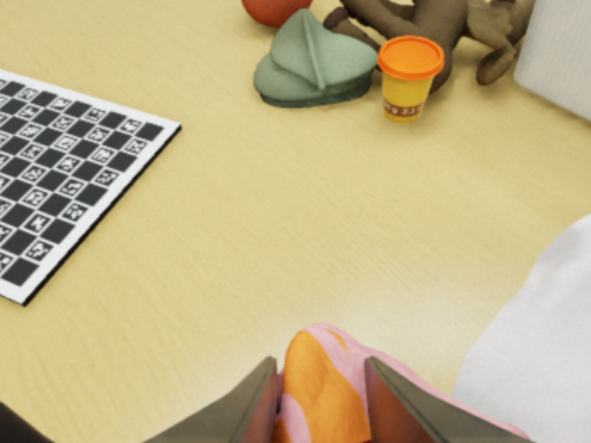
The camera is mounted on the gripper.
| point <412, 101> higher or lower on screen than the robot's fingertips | higher |
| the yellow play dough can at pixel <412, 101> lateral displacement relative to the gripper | 9 cm right |
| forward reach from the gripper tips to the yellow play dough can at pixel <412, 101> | 34 cm |
